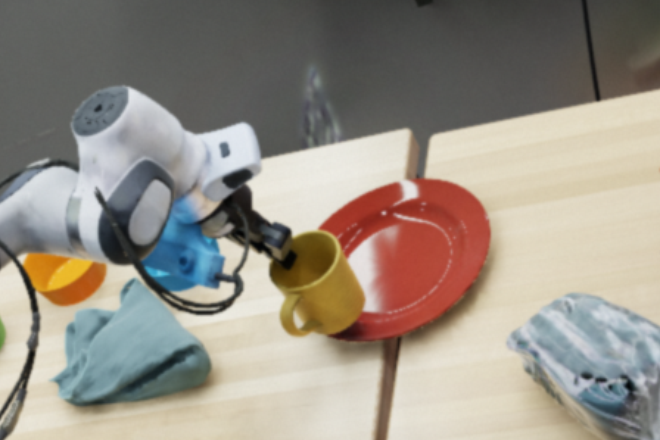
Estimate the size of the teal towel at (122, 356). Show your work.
Actual size ~ 18.6 cm
Edge pixels: (58, 395), (179, 323)
Size in pixels = sqrt((179 - 58)**2 + (395 - 323)**2) = 141 px
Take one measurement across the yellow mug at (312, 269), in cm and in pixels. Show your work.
Actual size ~ 12.2 cm
Edge pixels: (304, 232), (328, 333)
Size in pixels = sqrt((328 - 304)**2 + (333 - 232)**2) = 104 px
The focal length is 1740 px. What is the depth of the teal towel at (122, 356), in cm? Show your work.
Distance = focal length * actual size / size in pixels = 1740 * 18.6 / 141 = 229.5 cm
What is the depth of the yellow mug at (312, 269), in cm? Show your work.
Distance = focal length * actual size / size in pixels = 1740 * 12.2 / 104 = 204.1 cm
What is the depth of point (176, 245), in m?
1.899
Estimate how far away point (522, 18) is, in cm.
387.6
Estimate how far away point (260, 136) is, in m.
3.996
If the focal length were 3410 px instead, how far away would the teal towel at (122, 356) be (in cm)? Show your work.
Distance = focal length * actual size / size in pixels = 3410 * 18.6 / 141 = 449.8 cm
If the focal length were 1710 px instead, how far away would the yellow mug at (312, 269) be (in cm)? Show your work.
Distance = focal length * actual size / size in pixels = 1710 * 12.2 / 104 = 200.6 cm
